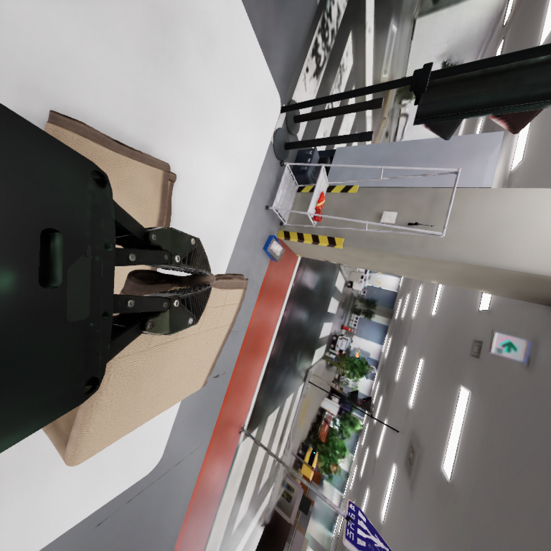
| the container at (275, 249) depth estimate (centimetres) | 216.8 |
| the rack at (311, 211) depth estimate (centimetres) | 188.2 |
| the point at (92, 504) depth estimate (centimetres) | 40.6 |
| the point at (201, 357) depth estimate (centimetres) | 26.2 |
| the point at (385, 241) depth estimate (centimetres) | 177.9 |
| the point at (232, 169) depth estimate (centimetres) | 50.9 |
